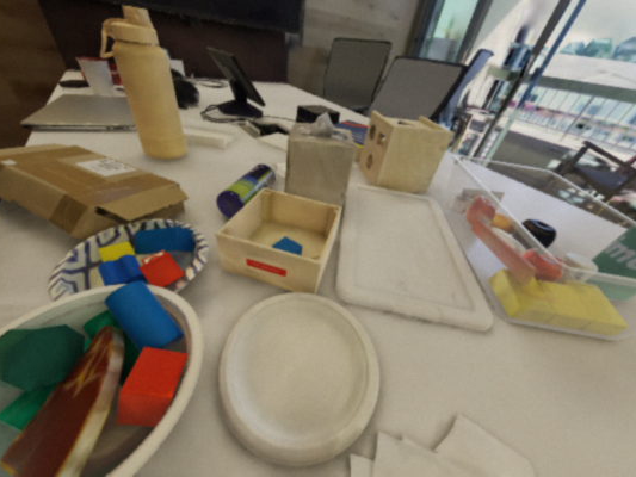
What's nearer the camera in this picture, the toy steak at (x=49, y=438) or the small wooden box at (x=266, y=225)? the toy steak
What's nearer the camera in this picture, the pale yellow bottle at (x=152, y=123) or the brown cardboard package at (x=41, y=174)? the brown cardboard package
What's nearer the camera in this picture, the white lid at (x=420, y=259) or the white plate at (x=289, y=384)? the white plate
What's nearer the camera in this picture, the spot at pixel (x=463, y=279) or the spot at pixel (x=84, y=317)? the spot at pixel (x=84, y=317)
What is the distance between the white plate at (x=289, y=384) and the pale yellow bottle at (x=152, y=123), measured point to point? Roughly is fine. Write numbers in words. fifty-six centimetres
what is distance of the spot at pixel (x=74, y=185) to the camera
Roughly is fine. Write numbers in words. thirty-two centimetres
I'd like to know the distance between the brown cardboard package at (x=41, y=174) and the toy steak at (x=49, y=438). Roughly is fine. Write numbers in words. thirty-seven centimetres
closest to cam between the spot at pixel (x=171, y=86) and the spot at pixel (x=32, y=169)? the spot at pixel (x=32, y=169)
